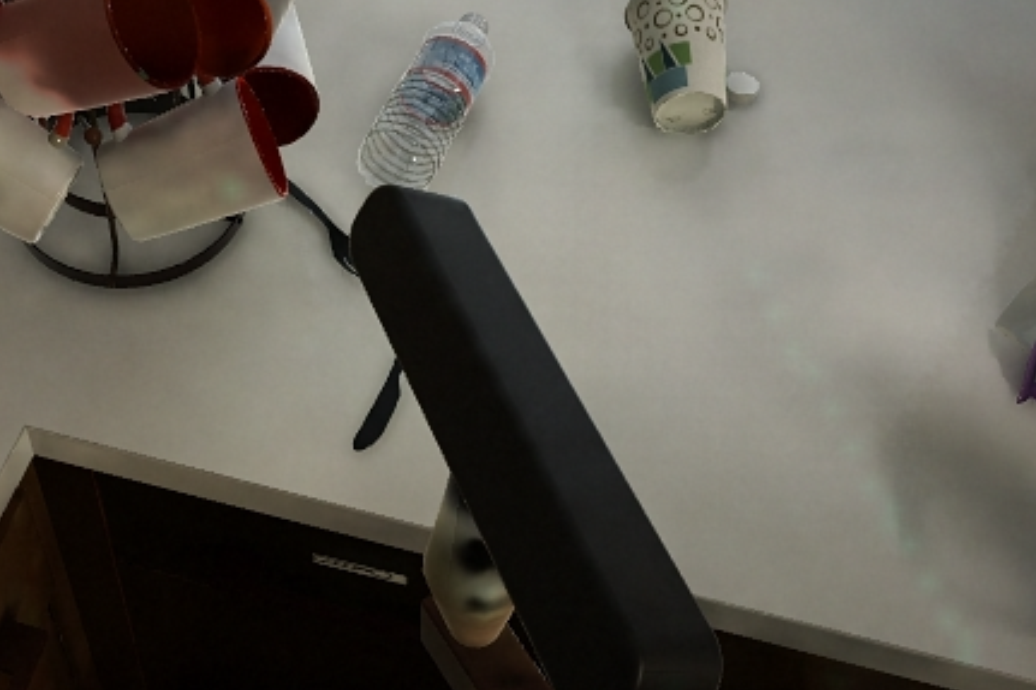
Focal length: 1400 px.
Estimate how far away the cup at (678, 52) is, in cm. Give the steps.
True span ≈ 7.2 cm
Edges: (637, 52), (725, 54)
Span in the image = √((725 − 637)² + (54 − 52)²) = 88 px
Depth = focal length × true span / span in the image = 1400 × 7.2 / 88 = 114.5 cm
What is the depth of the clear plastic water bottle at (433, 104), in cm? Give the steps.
True span ≈ 6.2 cm
Edges: (396, 84), (463, 121)
Span in the image = √((463 − 396)² + (121 − 84)²) = 77 px
Depth = focal length × true span / span in the image = 1400 × 6.2 / 77 = 112.7 cm
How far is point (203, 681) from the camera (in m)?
1.284
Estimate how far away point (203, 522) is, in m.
1.042
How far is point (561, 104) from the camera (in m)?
1.201
